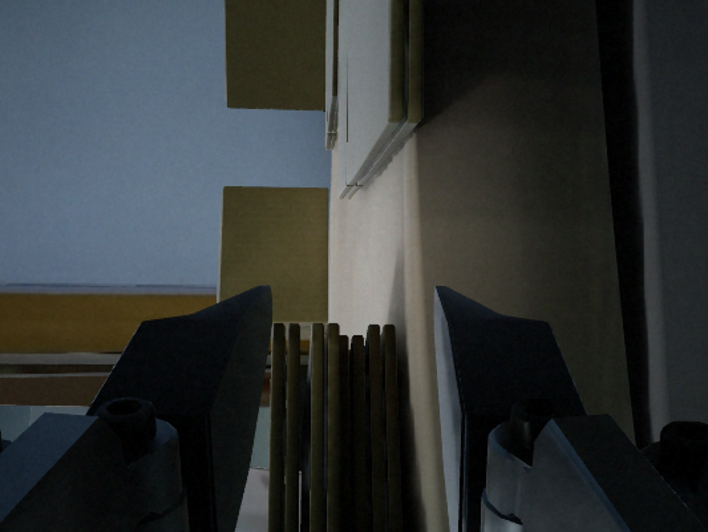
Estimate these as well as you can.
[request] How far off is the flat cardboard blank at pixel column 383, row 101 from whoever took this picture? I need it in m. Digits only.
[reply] 0.211
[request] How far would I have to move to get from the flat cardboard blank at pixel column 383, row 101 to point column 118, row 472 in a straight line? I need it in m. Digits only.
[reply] 0.140
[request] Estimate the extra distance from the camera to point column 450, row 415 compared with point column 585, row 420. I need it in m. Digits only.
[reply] 0.035
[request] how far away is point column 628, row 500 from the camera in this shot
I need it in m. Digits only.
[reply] 0.067
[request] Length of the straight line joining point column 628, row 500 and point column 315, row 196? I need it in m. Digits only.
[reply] 0.870
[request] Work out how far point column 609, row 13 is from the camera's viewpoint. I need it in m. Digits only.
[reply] 0.257
